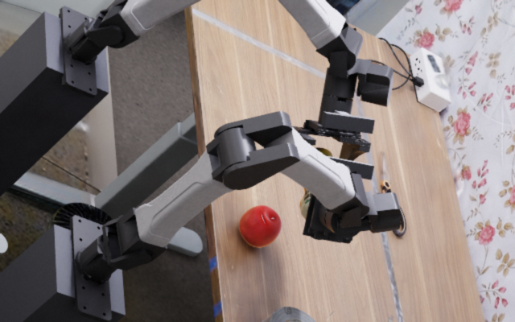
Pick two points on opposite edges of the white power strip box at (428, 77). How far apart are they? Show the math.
True size: about 15.5 cm
Edge pixels: (422, 47), (436, 111)
Size in the image = sqrt((436 - 422)^2 + (111 - 47)^2) = 66 px
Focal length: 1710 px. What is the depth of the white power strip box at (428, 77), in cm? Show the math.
Depth = focal length * true size / size in the image = 1710 * 15.5 / 66 = 401.6 cm
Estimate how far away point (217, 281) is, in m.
3.139
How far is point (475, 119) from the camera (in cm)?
389.1
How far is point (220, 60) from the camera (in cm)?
352.8
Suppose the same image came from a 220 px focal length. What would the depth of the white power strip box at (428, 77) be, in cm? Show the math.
Depth = focal length * true size / size in the image = 220 * 15.5 / 66 = 51.7 cm
